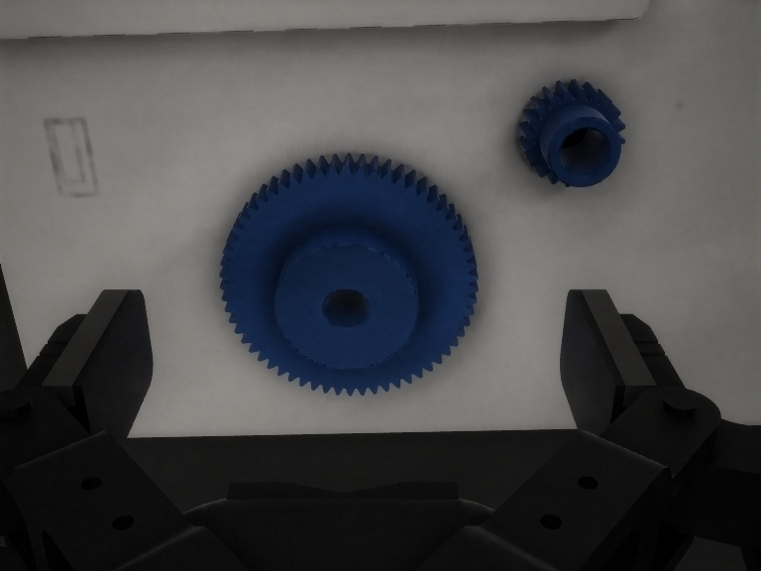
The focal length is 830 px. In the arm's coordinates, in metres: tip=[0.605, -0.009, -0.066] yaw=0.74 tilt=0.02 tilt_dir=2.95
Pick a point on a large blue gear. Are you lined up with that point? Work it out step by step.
Large blue gear: pixel (427, 259)
Spot straight below the gripper: (359, 284)
Offset right in the image ≈ 0.016 m
Offset up in the image ≈ 0.001 m
Image right, in the arm's axes = (cos(yaw), sin(yaw)) = (cos(0.74), sin(0.74)) = (0.738, 0.674)
Image up, in the arm's axes = (-sin(yaw), cos(yaw)) = (-0.674, 0.738)
Move = offset right × image right + offset up × image up = 0.016 × (0.738, 0.674) + 0.001 × (-0.674, 0.738) = (0.011, 0.012) m
Goal = tip + move = (0.605, -0.009) + (0.011, 0.012) = (0.616, 0.003) m
Distance to move = √(0.011² + 0.012²) = 0.016 m
Lined up (within 0.02 m)? 0.016 < 0.02, so yes
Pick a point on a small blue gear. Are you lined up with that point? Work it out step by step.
Small blue gear: pixel (574, 109)
Spot straight below the gripper: (359, 284)
Offset right in the image ≈ 0.046 m
Offset up in the image ≈ 0.038 m
Image right, in the arm's axes = (cos(yaw), sin(yaw)) = (cos(0.74), sin(0.74)) = (0.738, 0.674)
Image up, in the arm's axes = (-sin(yaw), cos(yaw)) = (-0.674, 0.738)
Move = offset right × image right + offset up × image up = 0.046 × (0.738, 0.674) + 0.038 × (-0.674, 0.738) = (0.008, 0.059) m
Goal = tip + move = (0.605, -0.009) + (0.008, 0.059) = (0.613, 0.050) m
Distance to move = √(0.008² + 0.059²) = 0.060 m
Lined up (within 0.02 m)? 0.060 ≥ 0.02, so no
